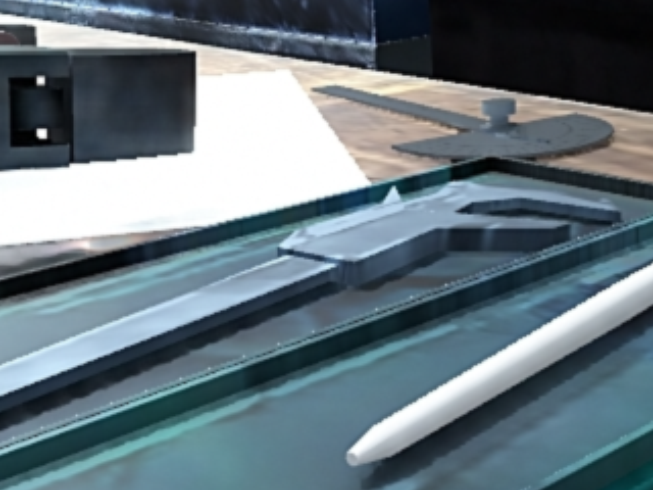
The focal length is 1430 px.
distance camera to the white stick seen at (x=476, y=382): 30 centimeters
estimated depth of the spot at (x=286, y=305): 38 centimeters
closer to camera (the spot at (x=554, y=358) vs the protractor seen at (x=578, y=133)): the spot at (x=554, y=358)
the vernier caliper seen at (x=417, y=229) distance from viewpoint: 41 centimeters
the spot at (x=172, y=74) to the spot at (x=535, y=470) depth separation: 20 centimeters
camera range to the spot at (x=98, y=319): 38 centimeters
